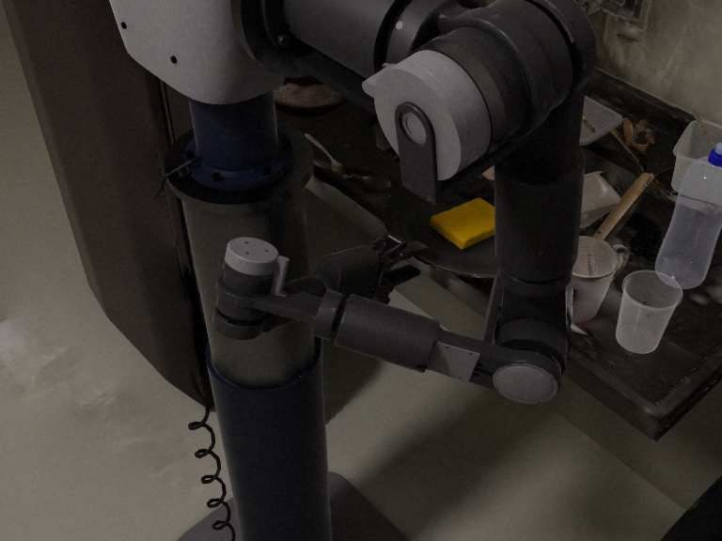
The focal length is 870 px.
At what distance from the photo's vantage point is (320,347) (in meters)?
1.342

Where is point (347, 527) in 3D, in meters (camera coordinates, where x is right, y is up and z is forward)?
(-0.031, -0.576, 1.944)

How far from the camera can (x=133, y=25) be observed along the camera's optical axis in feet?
3.020

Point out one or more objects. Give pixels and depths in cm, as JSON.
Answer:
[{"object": "clear drinking cup", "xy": [639, 293], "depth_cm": 115.0}, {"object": "spoon", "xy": [344, 171], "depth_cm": 143.1}]

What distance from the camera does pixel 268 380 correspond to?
1275 millimetres

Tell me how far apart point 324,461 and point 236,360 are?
0.357 metres

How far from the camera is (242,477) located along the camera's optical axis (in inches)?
57.46

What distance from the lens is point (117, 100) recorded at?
1.614 meters

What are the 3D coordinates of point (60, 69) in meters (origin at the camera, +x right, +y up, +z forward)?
(-0.602, 0.403, 1.739)

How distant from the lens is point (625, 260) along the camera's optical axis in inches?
46.97

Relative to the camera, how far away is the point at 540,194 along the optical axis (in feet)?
2.529

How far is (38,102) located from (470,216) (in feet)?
3.887

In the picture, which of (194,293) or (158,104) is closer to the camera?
(158,104)

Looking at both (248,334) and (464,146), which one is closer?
(464,146)

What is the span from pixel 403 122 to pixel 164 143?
105.9 cm

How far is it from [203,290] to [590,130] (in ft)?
2.446

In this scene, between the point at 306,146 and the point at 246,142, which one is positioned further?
the point at 306,146

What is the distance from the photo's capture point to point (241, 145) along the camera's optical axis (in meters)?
1.018
